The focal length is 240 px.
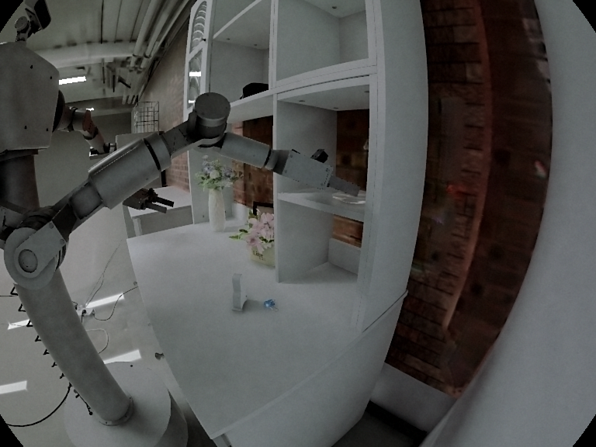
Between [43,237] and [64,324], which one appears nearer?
[43,237]

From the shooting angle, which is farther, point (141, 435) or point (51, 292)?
point (141, 435)

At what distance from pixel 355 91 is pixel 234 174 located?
0.761 metres

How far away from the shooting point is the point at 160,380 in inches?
28.87

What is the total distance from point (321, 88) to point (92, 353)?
946mm

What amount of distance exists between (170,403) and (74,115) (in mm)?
1113

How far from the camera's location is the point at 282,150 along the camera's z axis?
16.83 inches

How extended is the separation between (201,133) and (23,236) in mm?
293

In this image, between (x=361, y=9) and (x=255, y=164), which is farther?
(x=361, y=9)

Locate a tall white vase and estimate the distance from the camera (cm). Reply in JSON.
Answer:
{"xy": [213, 213], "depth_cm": 103.2}

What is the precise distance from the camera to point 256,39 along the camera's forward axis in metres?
0.754

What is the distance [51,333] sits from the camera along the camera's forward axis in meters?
0.354

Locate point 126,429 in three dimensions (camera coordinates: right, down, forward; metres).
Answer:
(-0.597, 0.718, 0.478)

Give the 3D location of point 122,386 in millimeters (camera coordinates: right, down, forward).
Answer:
(-713, 662, 647)

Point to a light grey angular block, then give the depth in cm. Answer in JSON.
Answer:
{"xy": [237, 302], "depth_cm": 54.7}

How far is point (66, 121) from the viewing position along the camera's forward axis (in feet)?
1.680

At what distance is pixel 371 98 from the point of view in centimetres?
35.6

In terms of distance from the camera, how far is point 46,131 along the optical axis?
1.136 ft

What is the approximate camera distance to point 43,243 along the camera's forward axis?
0.464ft
